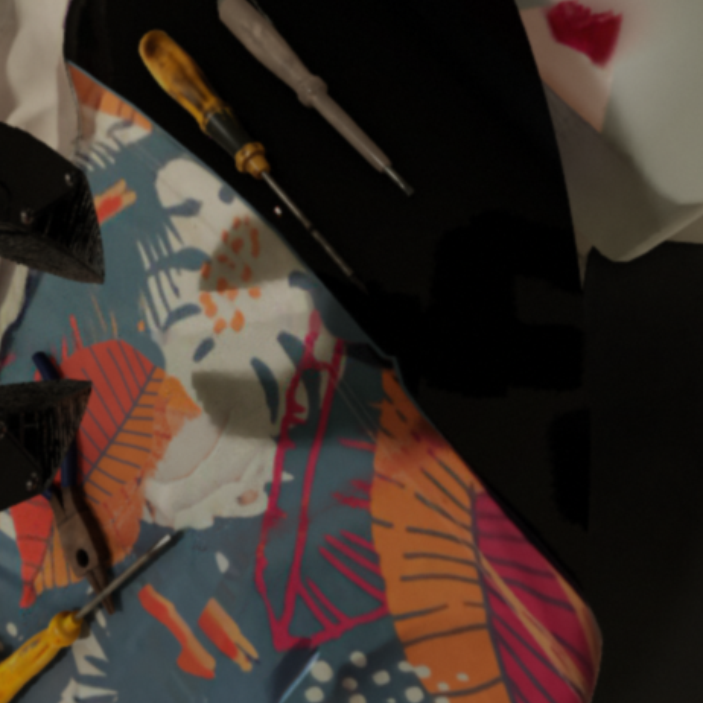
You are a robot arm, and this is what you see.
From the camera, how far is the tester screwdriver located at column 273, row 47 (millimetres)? About 210 millimetres
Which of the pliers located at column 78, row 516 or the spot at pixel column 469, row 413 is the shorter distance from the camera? The spot at pixel column 469, row 413
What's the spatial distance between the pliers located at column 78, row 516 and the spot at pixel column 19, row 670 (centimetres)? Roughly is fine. About 8 centimetres
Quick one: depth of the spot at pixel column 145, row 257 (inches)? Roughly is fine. About 9 inches
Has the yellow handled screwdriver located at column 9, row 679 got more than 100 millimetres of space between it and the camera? Yes
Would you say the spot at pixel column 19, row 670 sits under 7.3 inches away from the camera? No
